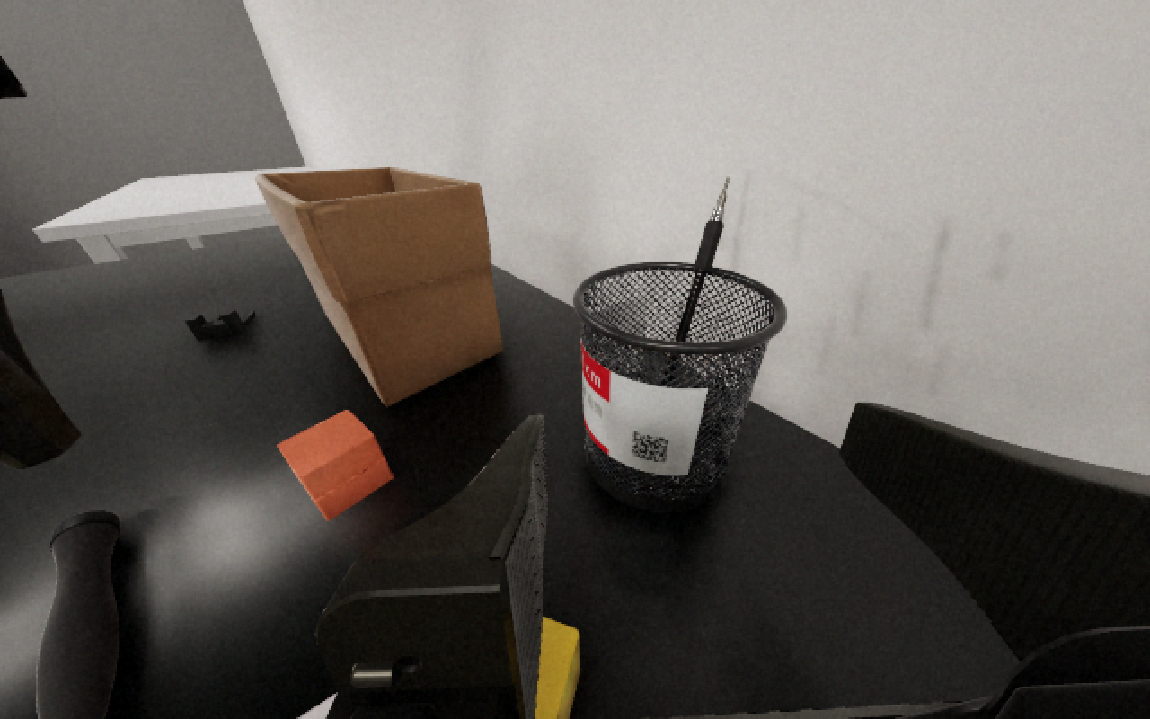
Query: Looking at the black mesh pen holder, how wide is it? (in metres) Reply in plain English.
Result: Maybe 0.074 meters.
Query: I want to know how far the black screwdriver seen at x=67, y=680 is from the camera. (in metres) Reply in plain English.
Result: Somewhere near 0.119 meters.
Query: Determine the length of the black mesh pen holder. (in metres) Reply in plain English.
Result: I'd put the black mesh pen holder at 0.128 meters.
